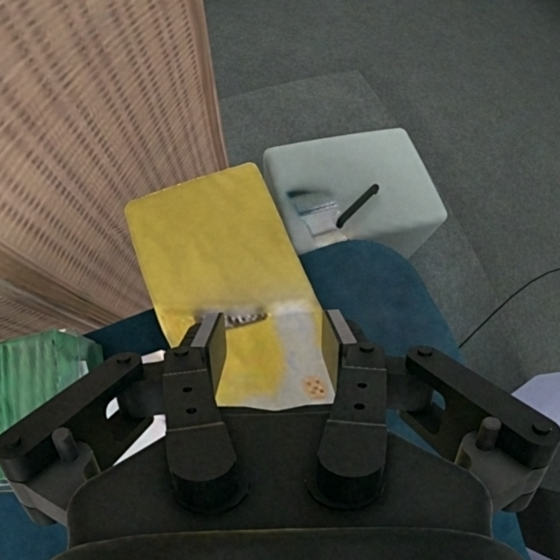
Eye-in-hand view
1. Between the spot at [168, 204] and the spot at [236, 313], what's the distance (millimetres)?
92mm
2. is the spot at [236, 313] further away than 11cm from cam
Yes
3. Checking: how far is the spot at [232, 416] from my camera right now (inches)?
3.2in
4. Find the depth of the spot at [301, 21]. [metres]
1.465m
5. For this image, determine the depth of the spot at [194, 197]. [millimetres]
236mm
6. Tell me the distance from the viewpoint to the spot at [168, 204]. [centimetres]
23.5cm
